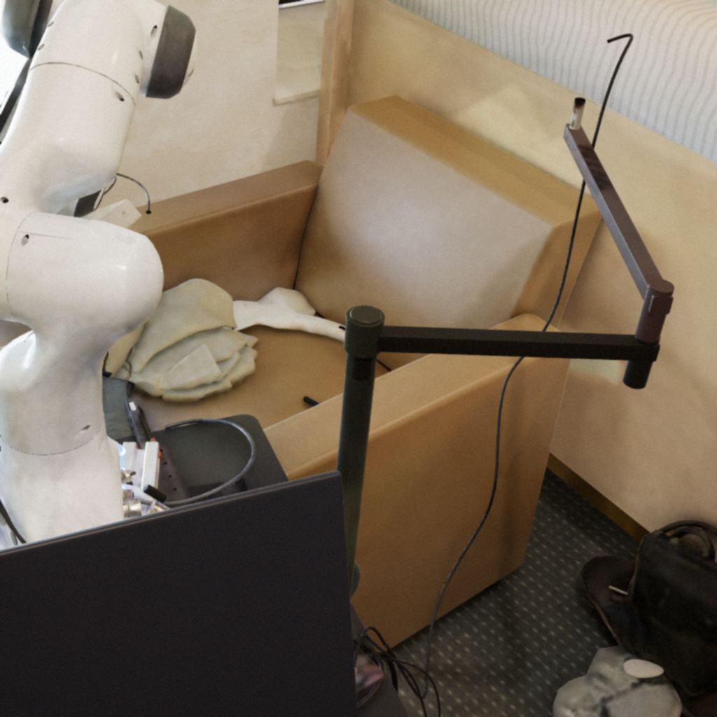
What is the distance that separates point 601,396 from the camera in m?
2.013

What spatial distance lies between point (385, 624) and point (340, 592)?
104.1 centimetres

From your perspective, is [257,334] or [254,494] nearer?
[254,494]

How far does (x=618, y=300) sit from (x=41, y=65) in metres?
1.173

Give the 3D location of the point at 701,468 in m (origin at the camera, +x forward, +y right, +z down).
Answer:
(1.864, 0.603, 0.193)

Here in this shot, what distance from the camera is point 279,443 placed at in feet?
5.014

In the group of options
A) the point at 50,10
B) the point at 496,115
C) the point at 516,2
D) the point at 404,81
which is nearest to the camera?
the point at 50,10

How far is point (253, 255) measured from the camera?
2.147 meters

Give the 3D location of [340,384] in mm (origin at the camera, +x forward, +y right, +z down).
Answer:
(2009, -34, 48)

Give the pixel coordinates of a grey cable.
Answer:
[234, 480]

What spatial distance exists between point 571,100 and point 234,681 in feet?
4.286

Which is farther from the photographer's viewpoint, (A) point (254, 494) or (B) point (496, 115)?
(B) point (496, 115)

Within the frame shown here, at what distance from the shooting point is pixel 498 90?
1.984m

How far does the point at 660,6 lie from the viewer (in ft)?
5.496

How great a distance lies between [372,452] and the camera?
5.184 ft

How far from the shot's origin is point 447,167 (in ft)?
6.354

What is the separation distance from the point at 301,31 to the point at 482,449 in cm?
135.2

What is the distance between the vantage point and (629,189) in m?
1.804
